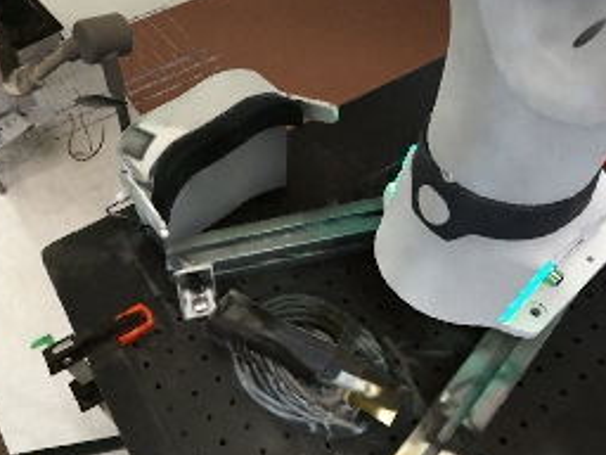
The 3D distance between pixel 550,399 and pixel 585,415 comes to 1.4 inches.
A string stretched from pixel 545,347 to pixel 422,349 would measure 4.4 inches.
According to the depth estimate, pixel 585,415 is 19.2 inches from the camera.
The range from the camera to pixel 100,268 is 21.6 inches.
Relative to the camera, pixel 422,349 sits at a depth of 19.8 inches.
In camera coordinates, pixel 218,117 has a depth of 18.9 inches.
